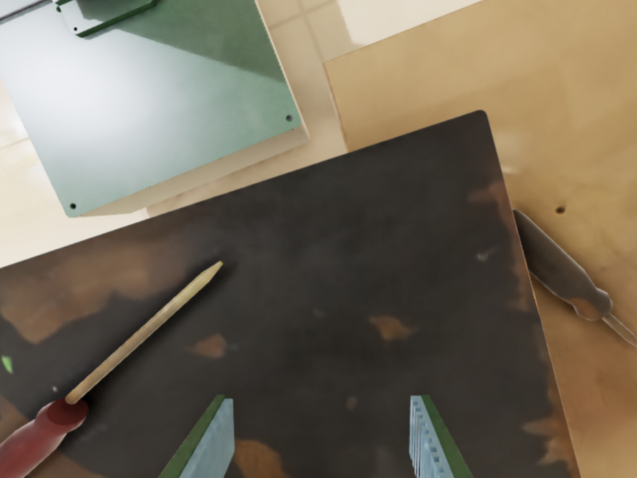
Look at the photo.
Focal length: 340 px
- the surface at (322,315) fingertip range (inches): 2.5
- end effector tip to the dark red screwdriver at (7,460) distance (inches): 6.7
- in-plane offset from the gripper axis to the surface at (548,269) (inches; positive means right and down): 5.1, -1.9
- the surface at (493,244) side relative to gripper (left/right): right
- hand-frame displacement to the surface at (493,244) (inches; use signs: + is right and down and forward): 3.6, -2.5, 2.3
